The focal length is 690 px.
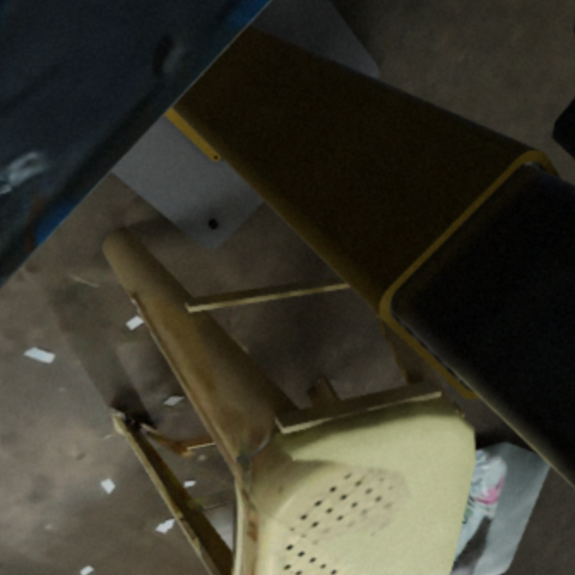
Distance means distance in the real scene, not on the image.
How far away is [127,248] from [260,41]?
1.432 feet

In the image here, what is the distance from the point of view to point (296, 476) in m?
0.786

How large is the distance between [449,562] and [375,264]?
0.658m

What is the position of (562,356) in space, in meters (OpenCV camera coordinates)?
(0.149, 0.038, 0.376)

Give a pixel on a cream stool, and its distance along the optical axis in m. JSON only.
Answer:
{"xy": [385, 471], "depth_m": 0.843}

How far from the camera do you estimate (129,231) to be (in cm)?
116.6

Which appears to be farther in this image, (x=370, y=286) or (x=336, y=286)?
(x=336, y=286)

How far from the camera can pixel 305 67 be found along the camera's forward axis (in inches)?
28.96

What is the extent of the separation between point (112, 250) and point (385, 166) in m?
0.708

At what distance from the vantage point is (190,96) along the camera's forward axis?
89.6 cm

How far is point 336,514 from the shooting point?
0.844 metres

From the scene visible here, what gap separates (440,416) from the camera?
0.842m

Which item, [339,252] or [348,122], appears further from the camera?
[348,122]

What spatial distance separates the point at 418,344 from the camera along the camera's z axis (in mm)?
512

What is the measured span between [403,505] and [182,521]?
382 mm

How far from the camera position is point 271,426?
32.11 inches

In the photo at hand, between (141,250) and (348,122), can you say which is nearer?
(348,122)

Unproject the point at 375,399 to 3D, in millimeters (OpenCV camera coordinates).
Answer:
(107, 136, 841)
